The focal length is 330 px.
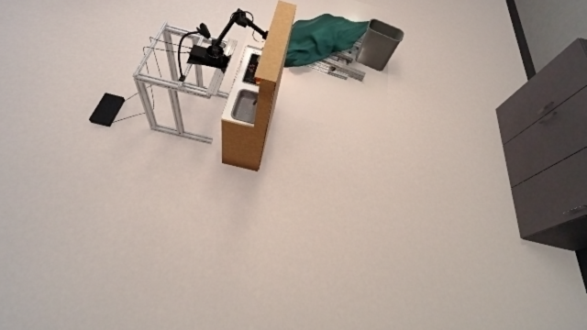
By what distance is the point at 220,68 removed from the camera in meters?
2.033

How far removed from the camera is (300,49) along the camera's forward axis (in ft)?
9.547

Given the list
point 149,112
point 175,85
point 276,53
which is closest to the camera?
point 276,53

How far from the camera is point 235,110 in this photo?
1.996m

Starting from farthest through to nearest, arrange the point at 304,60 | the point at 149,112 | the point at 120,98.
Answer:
the point at 304,60
the point at 120,98
the point at 149,112

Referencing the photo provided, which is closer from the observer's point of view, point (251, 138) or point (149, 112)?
point (251, 138)

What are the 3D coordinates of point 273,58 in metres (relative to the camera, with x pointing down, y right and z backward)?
(-0.543, -0.100, -1.652)

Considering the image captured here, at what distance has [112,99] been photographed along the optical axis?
241.2 centimetres

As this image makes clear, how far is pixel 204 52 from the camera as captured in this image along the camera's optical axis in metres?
2.012

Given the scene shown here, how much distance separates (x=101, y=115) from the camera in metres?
2.334

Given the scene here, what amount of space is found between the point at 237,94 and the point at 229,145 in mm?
336

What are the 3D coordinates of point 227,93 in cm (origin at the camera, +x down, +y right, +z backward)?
(-58.4, -53.9, -264.0)

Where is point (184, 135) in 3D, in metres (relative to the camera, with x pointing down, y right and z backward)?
(-0.218, -0.796, -2.383)

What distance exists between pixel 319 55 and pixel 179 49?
1.525 m

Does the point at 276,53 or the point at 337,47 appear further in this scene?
the point at 337,47

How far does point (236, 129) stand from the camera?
197.9cm

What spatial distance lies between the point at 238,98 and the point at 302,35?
4.353 feet

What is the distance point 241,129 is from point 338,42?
1.633m

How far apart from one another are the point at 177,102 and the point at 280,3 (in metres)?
0.887

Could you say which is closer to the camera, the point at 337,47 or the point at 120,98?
the point at 120,98

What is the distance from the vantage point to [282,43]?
1716mm

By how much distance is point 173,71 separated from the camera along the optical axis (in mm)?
2482

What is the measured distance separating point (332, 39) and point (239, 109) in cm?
149.6
